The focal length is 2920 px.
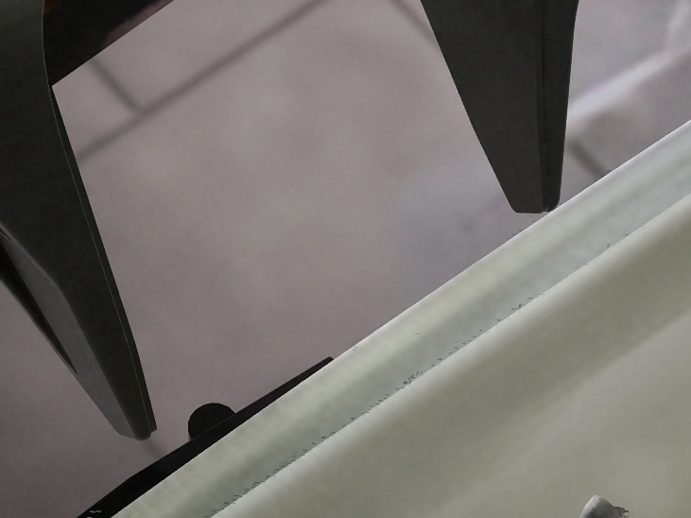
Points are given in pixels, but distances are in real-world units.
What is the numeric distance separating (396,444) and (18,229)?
30.6 centimetres

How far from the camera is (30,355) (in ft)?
5.591

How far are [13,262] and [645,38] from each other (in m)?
1.439

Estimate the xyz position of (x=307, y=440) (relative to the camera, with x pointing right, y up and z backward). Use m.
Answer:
(-0.011, -0.051, -0.818)

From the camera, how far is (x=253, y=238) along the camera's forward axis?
174.5 cm

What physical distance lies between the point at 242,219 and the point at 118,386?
135.8 centimetres

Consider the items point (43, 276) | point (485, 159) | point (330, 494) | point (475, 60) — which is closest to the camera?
point (43, 276)

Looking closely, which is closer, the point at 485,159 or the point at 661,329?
the point at 661,329

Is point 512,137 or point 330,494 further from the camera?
point 330,494

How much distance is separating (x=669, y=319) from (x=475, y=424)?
5.5cm

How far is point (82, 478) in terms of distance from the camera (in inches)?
65.57

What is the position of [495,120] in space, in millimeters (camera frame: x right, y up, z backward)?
(22, 20, -423)

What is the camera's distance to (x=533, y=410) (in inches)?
26.48

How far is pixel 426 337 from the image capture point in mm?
831

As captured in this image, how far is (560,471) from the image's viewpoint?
0.668 meters

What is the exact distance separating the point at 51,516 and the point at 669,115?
0.454m

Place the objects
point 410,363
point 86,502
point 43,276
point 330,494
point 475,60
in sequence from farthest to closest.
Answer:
point 86,502 > point 410,363 > point 330,494 > point 475,60 > point 43,276

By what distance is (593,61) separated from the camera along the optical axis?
5.936 feet

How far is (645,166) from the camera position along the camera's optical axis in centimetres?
85.9

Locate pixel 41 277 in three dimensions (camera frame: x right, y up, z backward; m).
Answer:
(-0.041, -0.002, -0.394)

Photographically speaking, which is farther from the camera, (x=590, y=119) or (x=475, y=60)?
(x=590, y=119)

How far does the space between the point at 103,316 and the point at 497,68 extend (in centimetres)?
7.1

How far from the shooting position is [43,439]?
167.8 cm
